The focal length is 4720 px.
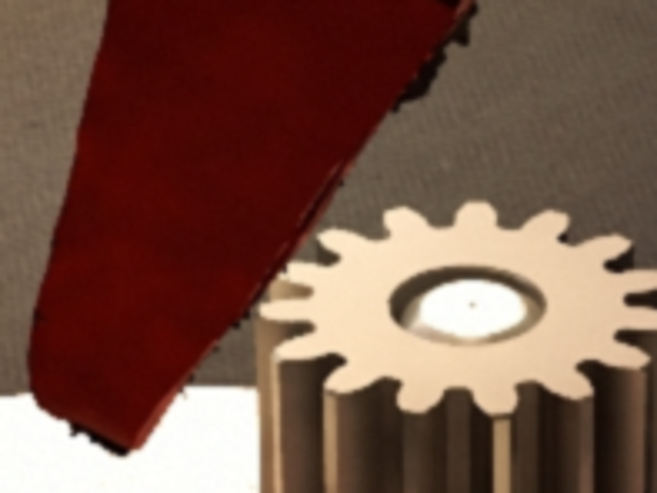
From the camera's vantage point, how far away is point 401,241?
0.485 metres

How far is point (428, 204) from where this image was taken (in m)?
0.559

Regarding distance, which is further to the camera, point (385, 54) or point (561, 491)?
point (561, 491)

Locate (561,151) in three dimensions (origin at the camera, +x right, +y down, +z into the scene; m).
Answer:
(0.028, -0.011, 0.570)

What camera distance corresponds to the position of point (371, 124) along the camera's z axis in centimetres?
35.2

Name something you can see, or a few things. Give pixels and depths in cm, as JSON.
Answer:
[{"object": "silver gear", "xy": [555, 471], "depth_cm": 46.4}]

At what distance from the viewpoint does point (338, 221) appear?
556 millimetres

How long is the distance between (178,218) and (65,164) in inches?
8.04

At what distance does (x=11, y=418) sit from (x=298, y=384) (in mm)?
49

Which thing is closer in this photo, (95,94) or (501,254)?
(95,94)

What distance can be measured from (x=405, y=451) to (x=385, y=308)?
0.80 inches

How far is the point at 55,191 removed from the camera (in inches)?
22.20

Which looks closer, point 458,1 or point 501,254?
point 458,1

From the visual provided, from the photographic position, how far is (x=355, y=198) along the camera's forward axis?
1.841 feet

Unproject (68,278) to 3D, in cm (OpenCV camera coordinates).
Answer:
(-2.1, 0.3, 37.5)

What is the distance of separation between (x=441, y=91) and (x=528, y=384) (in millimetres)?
127

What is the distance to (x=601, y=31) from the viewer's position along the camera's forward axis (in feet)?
1.958

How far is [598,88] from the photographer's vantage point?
584 millimetres
